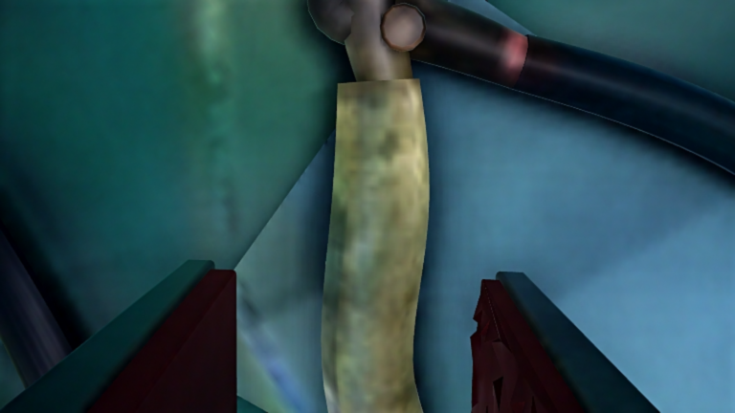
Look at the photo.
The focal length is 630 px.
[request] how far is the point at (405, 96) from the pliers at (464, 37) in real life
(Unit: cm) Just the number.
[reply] 1.2
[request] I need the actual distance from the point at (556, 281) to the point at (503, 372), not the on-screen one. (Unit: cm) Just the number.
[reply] 4.4
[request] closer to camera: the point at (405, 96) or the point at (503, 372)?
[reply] point at (503, 372)
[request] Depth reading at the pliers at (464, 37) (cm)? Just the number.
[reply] 8.7
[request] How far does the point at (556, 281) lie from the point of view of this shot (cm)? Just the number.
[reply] 10.3
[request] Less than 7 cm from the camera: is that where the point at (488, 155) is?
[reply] no
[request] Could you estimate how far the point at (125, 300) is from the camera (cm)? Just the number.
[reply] 10.6
